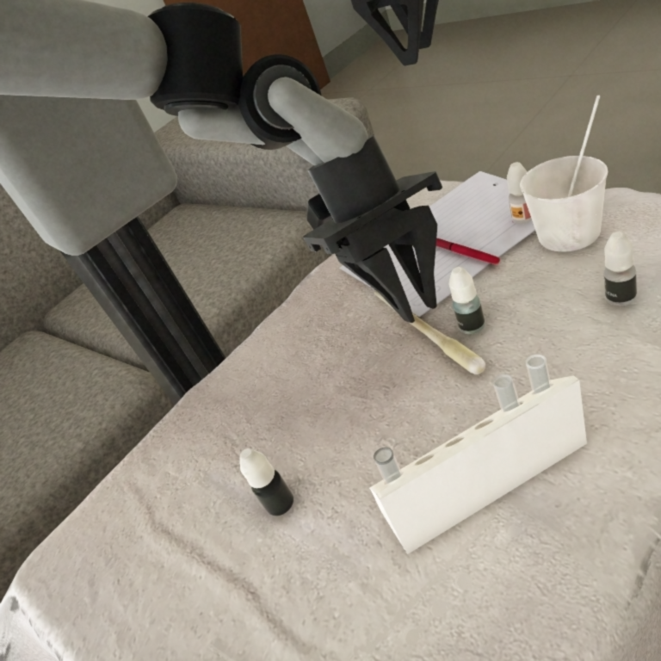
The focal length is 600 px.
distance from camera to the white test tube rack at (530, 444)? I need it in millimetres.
363
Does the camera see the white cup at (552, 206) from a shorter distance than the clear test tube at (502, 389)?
No.
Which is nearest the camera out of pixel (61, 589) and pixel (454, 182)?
pixel (61, 589)
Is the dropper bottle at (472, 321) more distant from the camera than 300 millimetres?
Yes.
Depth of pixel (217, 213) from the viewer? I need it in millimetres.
1741
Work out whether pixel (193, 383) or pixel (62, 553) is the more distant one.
pixel (193, 383)
